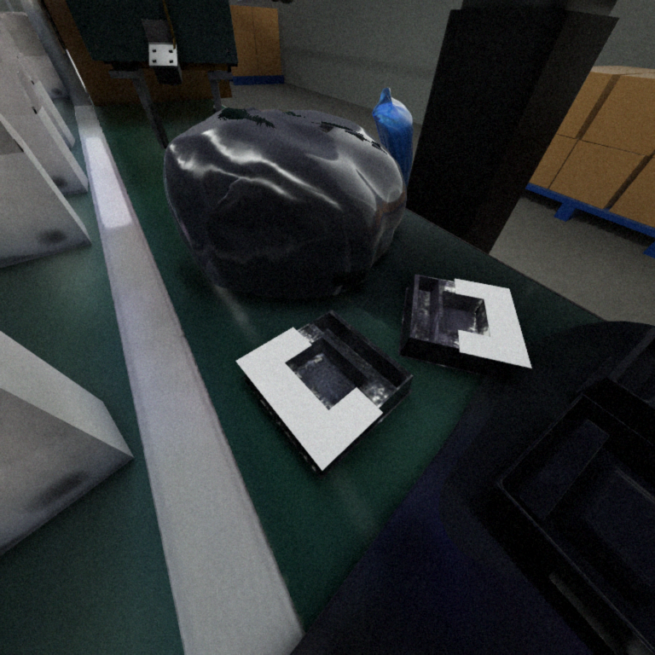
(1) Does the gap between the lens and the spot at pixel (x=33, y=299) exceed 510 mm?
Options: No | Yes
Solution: No
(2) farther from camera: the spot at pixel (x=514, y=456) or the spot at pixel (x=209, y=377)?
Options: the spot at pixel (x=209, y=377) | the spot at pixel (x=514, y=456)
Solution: the spot at pixel (x=209, y=377)
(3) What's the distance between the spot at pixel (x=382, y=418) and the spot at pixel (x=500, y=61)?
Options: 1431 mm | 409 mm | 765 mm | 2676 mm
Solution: 409 mm
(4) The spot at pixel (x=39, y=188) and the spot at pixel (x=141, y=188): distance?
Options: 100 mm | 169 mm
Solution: 169 mm
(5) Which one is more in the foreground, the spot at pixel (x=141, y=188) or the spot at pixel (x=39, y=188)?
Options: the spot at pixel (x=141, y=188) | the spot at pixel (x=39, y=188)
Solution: the spot at pixel (x=39, y=188)
